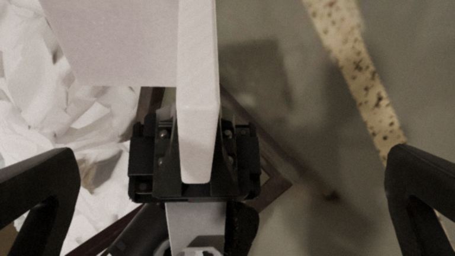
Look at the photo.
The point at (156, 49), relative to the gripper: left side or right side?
left
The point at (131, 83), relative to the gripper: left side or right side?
left
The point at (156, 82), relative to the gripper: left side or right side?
left
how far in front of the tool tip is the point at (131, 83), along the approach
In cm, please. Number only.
13.5
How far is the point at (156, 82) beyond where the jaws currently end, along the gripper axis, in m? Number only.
0.136
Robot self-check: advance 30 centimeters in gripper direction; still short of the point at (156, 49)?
no
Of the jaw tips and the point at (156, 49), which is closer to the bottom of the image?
the jaw tips
